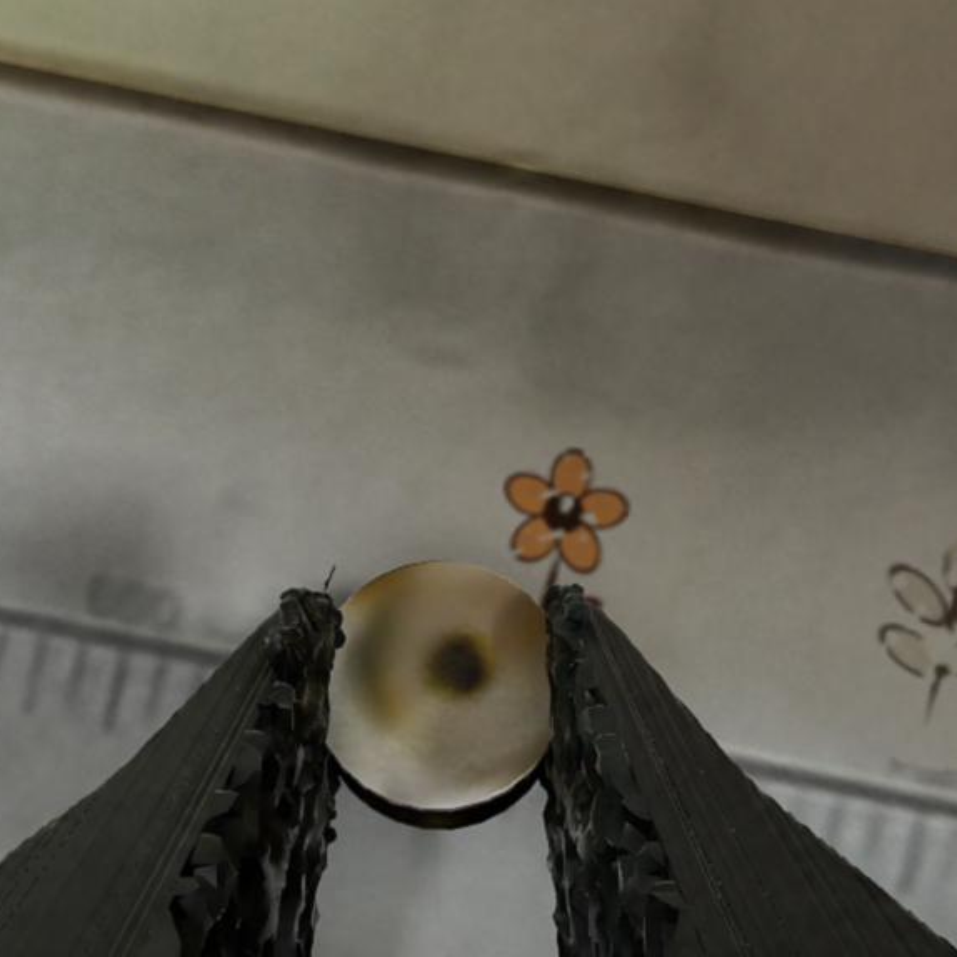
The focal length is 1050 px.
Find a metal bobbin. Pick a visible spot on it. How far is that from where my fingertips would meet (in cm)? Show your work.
Where the fingertips would meet: pixel (441, 645), depth: about 10.0 cm
Metal bobbin: pixel (439, 739), depth: about 9.3 cm
Ahead = object depth - fingertip depth = 9.3 - 10.0 = -0.7 cm
Right of the fingertips: about 0.0 cm
Down from the fingertips: about 0.7 cm
Straight-line distance = sqrt(ahead^2 + right^2 + down^2) = sqrt((-0.7)^2 + 0.0^2 + 0.7^2) = 1.0 cm
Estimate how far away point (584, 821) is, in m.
0.07
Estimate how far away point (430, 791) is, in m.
0.09
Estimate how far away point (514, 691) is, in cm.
9.6
